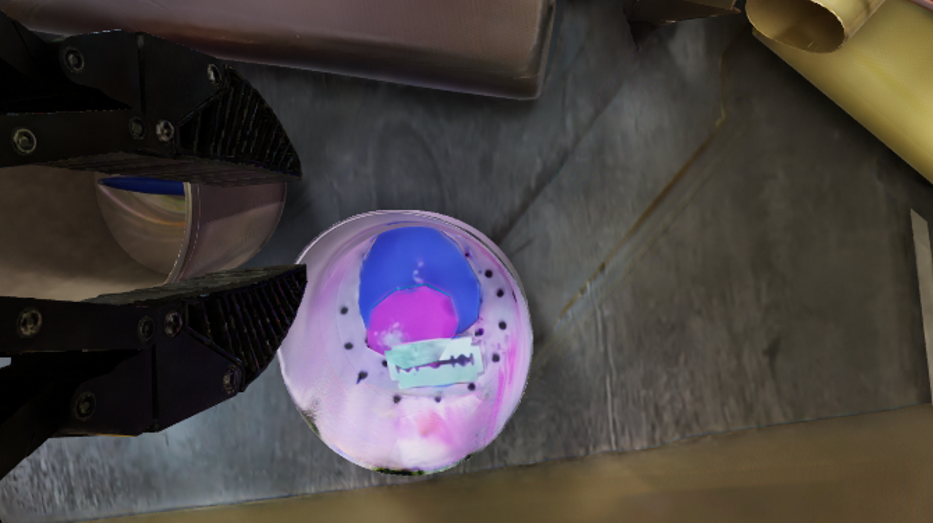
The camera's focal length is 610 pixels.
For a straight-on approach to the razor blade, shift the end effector 3.4 cm to the right and 6.1 cm down.
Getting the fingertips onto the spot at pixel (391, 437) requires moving 1.7 cm to the right, 9.2 cm down and 7.9 cm forward.
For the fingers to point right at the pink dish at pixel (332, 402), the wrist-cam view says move down.
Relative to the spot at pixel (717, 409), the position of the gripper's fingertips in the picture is higher.
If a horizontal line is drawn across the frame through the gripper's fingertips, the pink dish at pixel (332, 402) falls below it.
